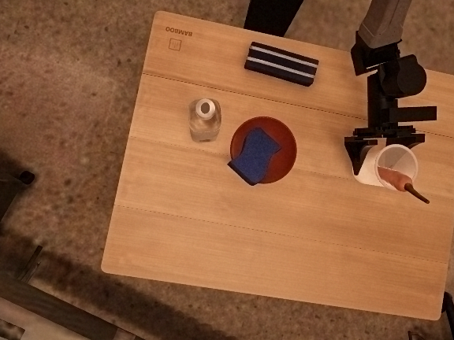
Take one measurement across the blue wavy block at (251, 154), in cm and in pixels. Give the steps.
Physical span ≈ 6.7 cm
Endpoints: (241, 147), (268, 165)
Apparent span = √((268 − 241)² + (165 − 147)²) = 32 px
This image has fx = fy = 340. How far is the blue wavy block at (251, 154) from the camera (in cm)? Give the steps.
Distance from the camera = focal length × physical span / apparent span = 340 × 6.7 / 32 = 71.2 cm
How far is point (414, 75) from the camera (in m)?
0.605
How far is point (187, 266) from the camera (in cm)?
76.4
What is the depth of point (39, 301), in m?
0.812
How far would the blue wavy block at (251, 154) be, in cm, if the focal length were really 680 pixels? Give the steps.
Distance from the camera = focal length × physical span / apparent span = 680 × 6.7 / 32 = 142.4 cm
